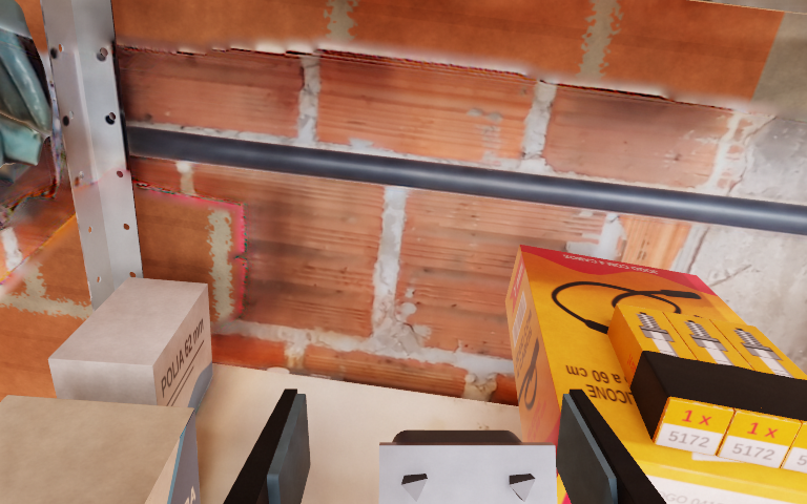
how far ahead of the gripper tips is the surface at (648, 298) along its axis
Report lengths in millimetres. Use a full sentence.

The approach depth from the fingertips to the surface at (648, 298) is about 165 millimetres.

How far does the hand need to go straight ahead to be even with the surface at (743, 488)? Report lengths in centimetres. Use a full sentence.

Along the tool axis, the surface at (743, 488) sits beyond the tool tip by 1.4 centimetres.

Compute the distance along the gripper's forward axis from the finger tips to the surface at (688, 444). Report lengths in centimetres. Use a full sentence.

The approach depth from the fingertips to the surface at (688, 444) is about 2.6 centimetres.

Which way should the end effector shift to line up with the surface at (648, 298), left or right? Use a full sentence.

The surface at (648, 298) lies to the gripper's right.

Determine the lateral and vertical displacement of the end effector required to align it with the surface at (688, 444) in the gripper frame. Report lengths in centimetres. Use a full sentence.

To center the surface at (688, 444) on the tool axis, the gripper moves 10.4 centimetres right and 2.7 centimetres down.

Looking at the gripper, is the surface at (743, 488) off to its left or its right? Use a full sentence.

The side of the gripper that the surface at (743, 488) is on is the right.

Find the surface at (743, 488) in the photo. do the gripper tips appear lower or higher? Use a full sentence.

The gripper tips are higher in the photo.

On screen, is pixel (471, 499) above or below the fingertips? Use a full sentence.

Pixel (471, 499) appears below the fingertips in the photo.

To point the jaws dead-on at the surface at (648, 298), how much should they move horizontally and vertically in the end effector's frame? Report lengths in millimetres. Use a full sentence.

The sideways and vertical offset from the gripper's axis to the surface at (648, 298) is 152 millimetres right and 21 millimetres down.

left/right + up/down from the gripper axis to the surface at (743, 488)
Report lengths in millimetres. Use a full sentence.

Aligning the claw with the surface at (743, 488) in the gripper's own frame takes 120 millimetres right and 37 millimetres down.

